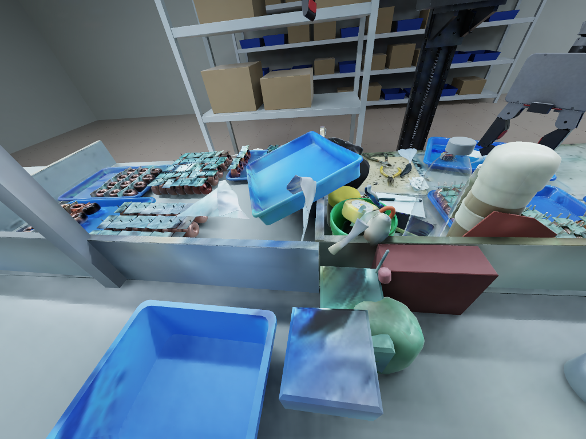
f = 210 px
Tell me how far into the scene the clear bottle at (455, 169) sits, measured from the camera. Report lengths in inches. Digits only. 11.3
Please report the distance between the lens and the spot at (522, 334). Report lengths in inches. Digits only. 13.3
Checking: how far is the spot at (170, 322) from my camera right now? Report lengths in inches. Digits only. 14.3
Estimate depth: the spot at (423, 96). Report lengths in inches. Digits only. 43.5
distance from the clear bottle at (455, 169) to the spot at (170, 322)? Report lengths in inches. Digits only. 19.8
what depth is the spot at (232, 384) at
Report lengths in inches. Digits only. 12.5
